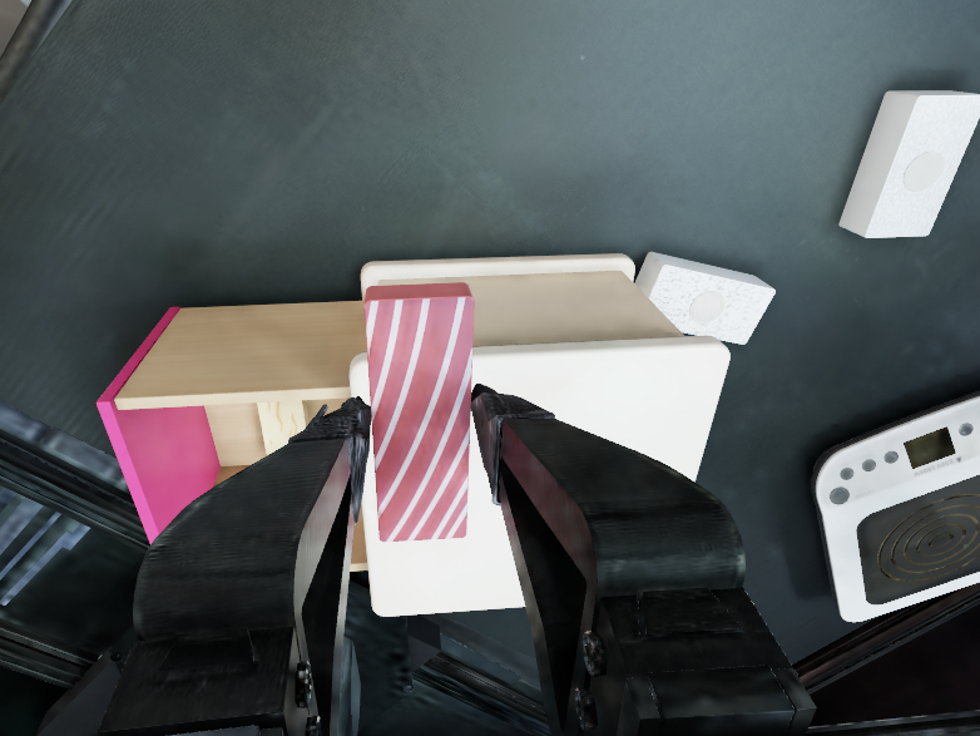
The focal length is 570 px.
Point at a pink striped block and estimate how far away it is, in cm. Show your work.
Location: (430, 457)
Endpoints: (371, 414), (471, 410)
Size in pixels = sqrt((471 - 371)**2 + (414 - 410)**2) = 100 px
True size ~ 2.5 cm
Depth = focal length * true size / size in pixels = 570 * 2.5 / 100 = 14.2 cm
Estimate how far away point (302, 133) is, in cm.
27.5
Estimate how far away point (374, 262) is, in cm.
30.5
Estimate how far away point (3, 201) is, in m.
0.280
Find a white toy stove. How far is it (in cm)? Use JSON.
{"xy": [956, 483], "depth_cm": 38.3}
